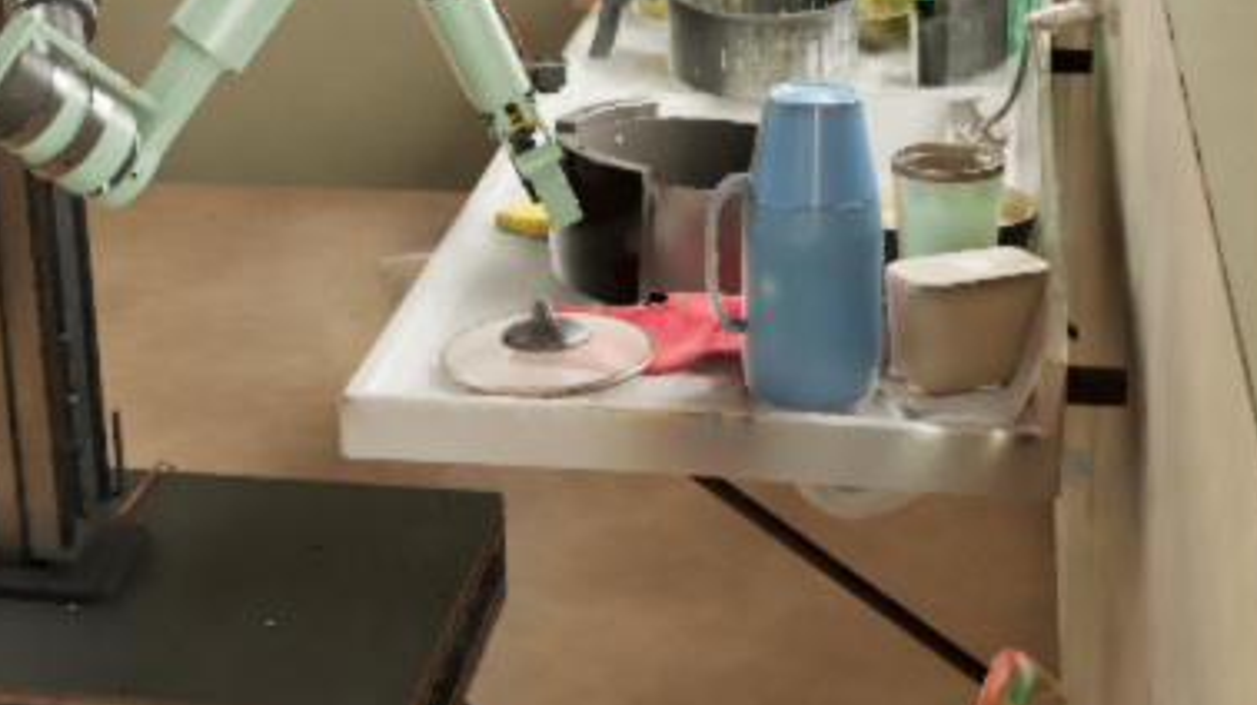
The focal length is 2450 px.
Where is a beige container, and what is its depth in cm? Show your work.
Location: (982, 304)
Edges: (966, 253), (975, 392)
Size in the image = sqrt((975 - 966)^2 + (392 - 253)^2) = 139 px
Physical size ≈ 10.9 cm
Distance = focal length * physical size / size in the image = 2450 * 10.9 / 139 = 192.1 cm
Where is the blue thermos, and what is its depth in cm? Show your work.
Location: (809, 320)
Edges: (789, 409), (795, 206)
Size in the image = sqrt((795 - 789)^2 + (409 - 206)^2) = 203 px
Physical size ≈ 16.0 cm
Distance = focal length * physical size / size in the image = 2450 * 16.0 / 203 = 193.1 cm
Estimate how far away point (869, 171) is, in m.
1.82
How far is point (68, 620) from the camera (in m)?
2.59
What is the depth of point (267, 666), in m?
2.47
